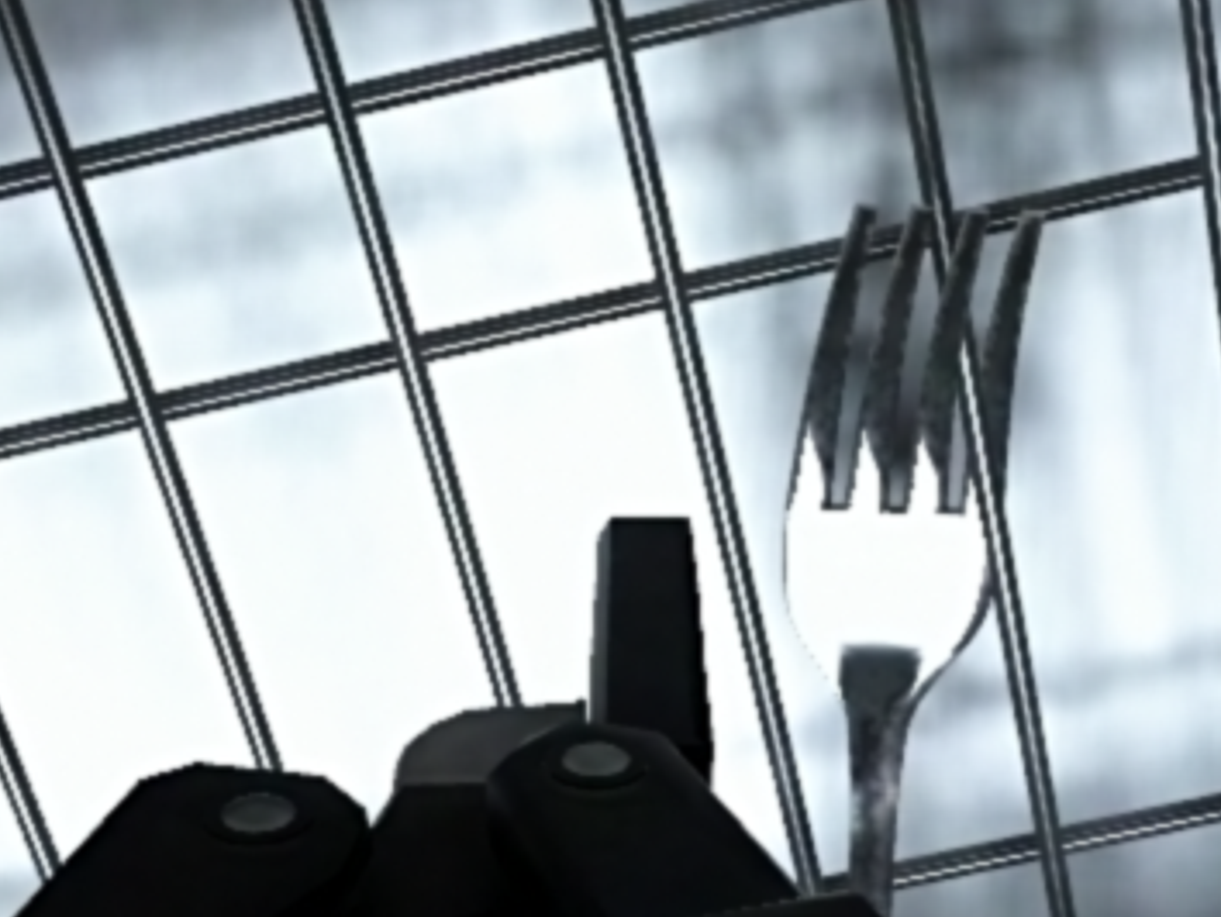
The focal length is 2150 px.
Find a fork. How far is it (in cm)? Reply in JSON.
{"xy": [922, 580], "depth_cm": 22.7}
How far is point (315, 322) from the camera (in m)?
0.243
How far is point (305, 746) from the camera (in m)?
0.264
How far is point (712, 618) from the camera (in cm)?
25.8
